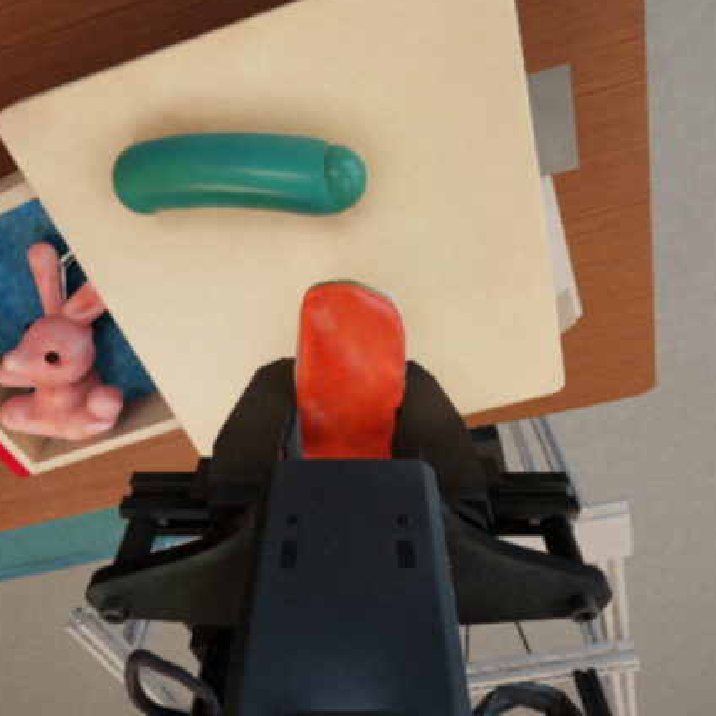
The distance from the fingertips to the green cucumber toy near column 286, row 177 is 6.2cm.
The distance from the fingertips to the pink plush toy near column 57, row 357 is 13.2cm.
